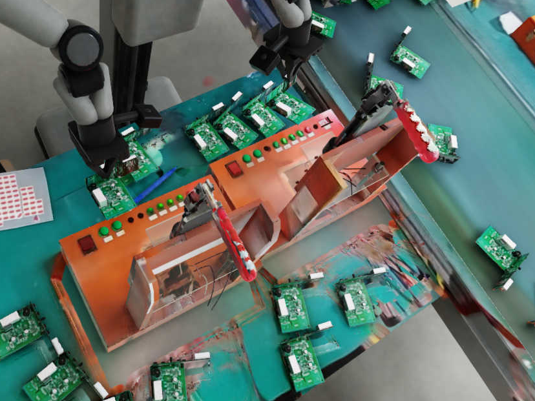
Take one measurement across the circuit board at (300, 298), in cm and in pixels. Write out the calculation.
True span ≈ 8.9 cm
Opposite edges: (296, 280), (307, 328)
Span in the image = √((307 - 296)² + (328 - 280)²) = 49 px
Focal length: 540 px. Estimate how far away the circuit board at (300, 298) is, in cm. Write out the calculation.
Distance from the camera = focal length × true span / span in the image = 540 × 8.9 / 49 = 98.1 cm
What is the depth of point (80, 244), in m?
0.920
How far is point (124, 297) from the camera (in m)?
0.899
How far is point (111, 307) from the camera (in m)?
0.889
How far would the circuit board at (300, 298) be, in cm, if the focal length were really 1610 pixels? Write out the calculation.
Distance from the camera = focal length × true span / span in the image = 1610 × 8.9 / 49 = 292.4 cm
